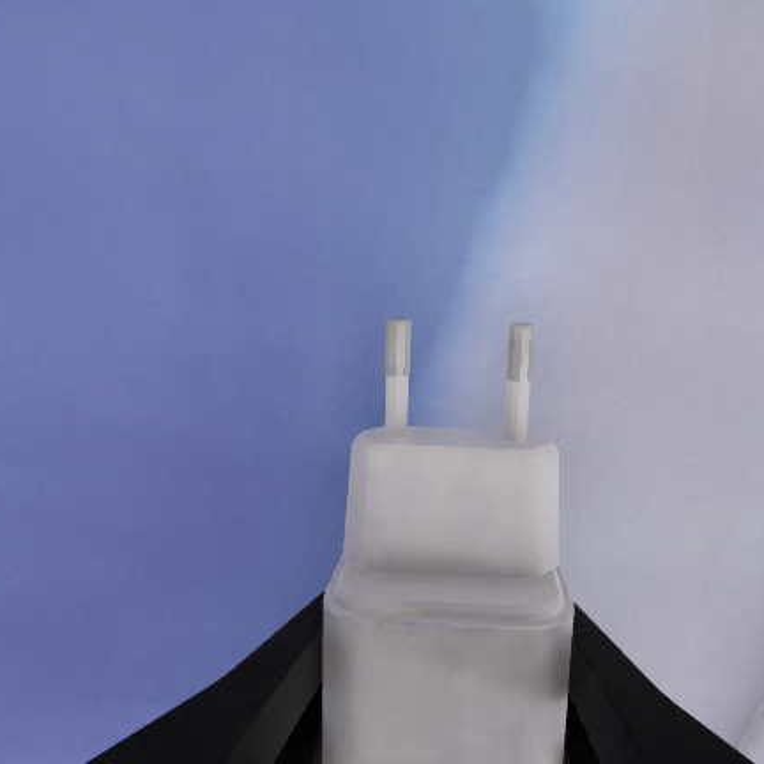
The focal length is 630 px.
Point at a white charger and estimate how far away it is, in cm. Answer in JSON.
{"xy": [494, 669], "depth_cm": 8.9}
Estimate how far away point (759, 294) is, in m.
0.153
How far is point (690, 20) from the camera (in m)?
0.127
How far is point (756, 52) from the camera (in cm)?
13.4
